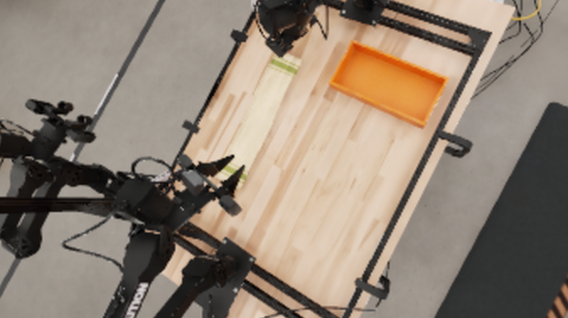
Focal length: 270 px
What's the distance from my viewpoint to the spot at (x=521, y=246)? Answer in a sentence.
It's 119.0 centimetres away.
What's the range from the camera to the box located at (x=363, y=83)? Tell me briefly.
Looks like 82.3 centimetres.
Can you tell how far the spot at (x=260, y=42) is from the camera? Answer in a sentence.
That's 99.4 centimetres.
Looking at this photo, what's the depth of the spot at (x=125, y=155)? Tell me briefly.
230.4 centimetres from the camera.
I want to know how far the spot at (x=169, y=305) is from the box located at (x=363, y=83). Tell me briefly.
About 77.0 centimetres apart.
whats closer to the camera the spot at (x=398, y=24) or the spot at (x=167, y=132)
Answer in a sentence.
Pretty sure it's the spot at (x=398, y=24).
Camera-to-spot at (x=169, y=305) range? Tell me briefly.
Around 67.9 centimetres.
